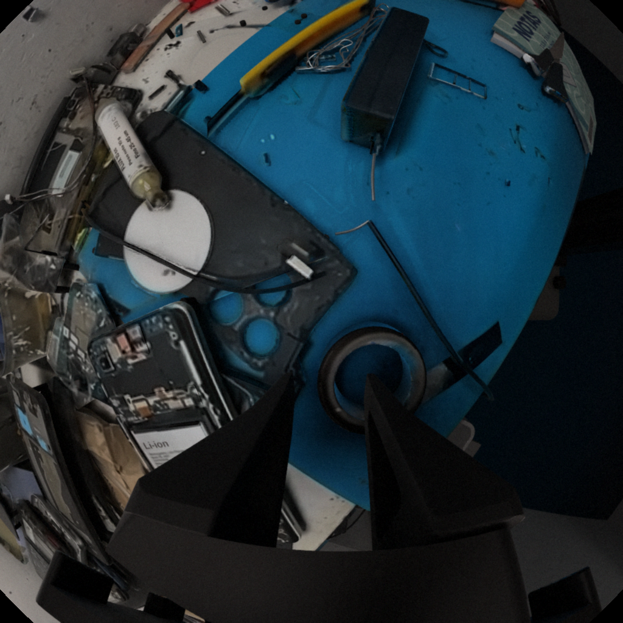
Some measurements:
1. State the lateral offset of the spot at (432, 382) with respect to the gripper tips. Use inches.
right by 2.2 in
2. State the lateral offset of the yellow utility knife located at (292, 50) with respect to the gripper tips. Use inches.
left by 0.9 in
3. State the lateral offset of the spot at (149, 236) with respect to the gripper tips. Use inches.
left by 3.9 in
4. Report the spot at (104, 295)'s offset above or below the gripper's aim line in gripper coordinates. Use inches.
up by 0.7 in
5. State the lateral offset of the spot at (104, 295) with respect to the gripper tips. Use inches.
left by 5.7 in
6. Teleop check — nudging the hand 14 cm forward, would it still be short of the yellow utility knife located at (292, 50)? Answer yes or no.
no
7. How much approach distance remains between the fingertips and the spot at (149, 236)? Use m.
0.047 m
